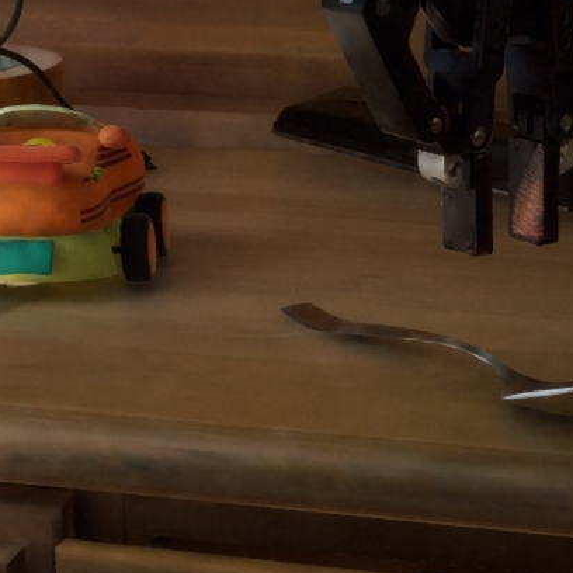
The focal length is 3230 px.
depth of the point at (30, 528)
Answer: ~1.13 m.
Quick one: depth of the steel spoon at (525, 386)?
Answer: ~1.12 m.
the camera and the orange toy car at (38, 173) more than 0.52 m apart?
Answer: Yes.
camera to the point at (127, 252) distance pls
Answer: ~1.29 m.
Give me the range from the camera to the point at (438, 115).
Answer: ~1.11 m.
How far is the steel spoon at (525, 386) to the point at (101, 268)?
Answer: ~0.22 m.
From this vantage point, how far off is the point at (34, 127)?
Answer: ~1.32 m.
